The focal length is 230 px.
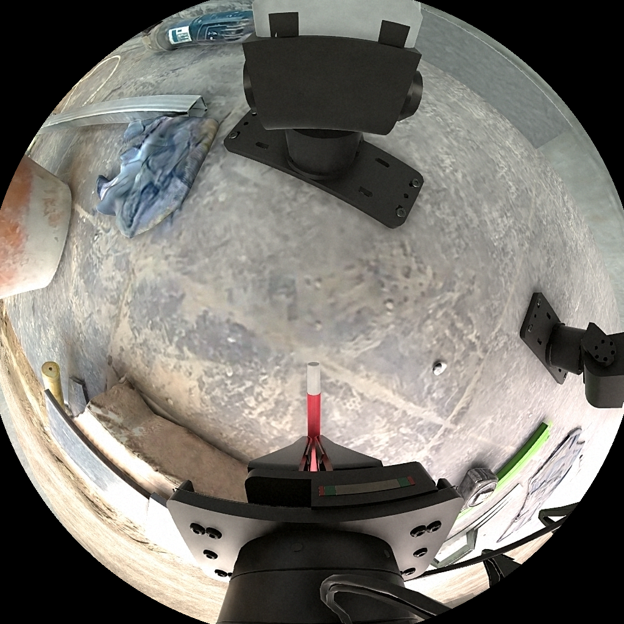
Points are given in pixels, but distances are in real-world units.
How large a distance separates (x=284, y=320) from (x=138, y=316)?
16.9 cm

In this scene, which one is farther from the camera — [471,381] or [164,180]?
[471,381]

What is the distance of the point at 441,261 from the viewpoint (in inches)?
7.70

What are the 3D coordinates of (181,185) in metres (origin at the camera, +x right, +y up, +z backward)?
(-0.126, 0.123, -0.171)

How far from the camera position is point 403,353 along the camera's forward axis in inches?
8.03

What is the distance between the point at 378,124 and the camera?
8.0 centimetres

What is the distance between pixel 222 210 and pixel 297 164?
83 mm

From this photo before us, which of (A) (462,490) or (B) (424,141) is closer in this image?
(B) (424,141)

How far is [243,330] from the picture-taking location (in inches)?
7.94

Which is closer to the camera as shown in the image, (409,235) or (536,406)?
(409,235)

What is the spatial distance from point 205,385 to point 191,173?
0.216 metres

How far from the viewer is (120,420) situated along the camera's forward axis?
156 millimetres

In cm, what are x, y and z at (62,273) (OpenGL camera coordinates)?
(-39.2, 6.0, -19.4)

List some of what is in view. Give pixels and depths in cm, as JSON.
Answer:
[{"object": "long metal bar", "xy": [170, 109], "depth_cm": 14.6}, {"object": "tape measure", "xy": [475, 479], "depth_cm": 19.5}, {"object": "blue rag", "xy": [155, 189], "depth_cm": 16.8}, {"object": "long grey tile", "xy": [136, 496], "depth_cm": 13.0}]

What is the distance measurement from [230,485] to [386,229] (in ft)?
0.970

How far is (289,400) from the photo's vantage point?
208 mm

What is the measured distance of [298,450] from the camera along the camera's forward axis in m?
0.099

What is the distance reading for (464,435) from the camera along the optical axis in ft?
0.706
